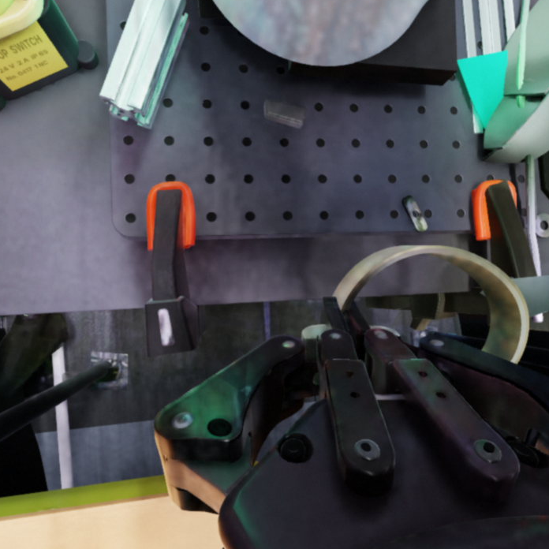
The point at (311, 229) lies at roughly 9 in from the camera.
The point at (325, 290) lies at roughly 10 in from the camera.
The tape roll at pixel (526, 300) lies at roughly 6 in from the camera.
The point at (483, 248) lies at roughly 10 in from the camera.
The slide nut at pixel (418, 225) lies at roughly 9 in from the camera.
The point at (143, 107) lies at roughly 8 in from the camera.
